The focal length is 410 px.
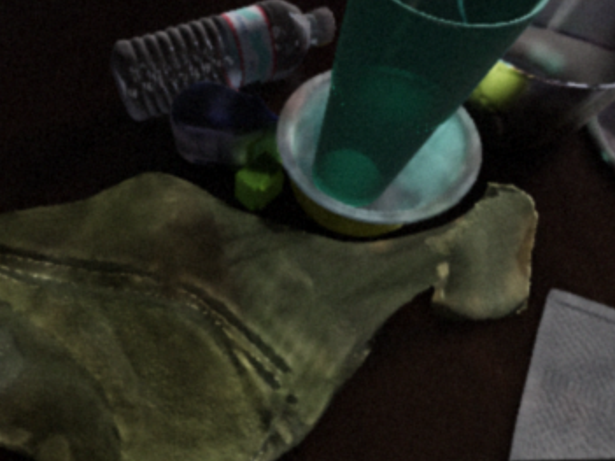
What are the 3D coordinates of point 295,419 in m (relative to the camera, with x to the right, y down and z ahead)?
(-0.013, 0.116, 0.246)

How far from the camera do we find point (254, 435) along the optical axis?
0.759 feet

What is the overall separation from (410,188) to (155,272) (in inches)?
8.53

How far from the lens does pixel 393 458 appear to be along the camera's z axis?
0.264 m

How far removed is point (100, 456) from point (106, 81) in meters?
0.325

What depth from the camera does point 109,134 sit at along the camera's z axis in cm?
34.2

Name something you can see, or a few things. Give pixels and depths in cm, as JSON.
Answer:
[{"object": "clear plastic bottle", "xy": [146, 63], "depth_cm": 30.6}, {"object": "green block", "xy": [263, 184], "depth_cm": 30.8}, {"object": "green cloth", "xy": [63, 309], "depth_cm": 21.7}]

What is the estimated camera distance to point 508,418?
0.291 metres

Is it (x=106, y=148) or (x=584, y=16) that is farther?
(x=584, y=16)

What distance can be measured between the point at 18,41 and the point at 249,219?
32.6cm

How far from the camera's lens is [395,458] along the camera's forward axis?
0.264 meters

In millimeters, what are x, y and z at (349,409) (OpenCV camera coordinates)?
(20, 118, 272)

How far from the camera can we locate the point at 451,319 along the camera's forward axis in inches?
12.38

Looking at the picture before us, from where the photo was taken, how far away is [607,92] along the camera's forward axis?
1.113 ft

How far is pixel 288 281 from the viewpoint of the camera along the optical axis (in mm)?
288

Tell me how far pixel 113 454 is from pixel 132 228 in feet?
0.448
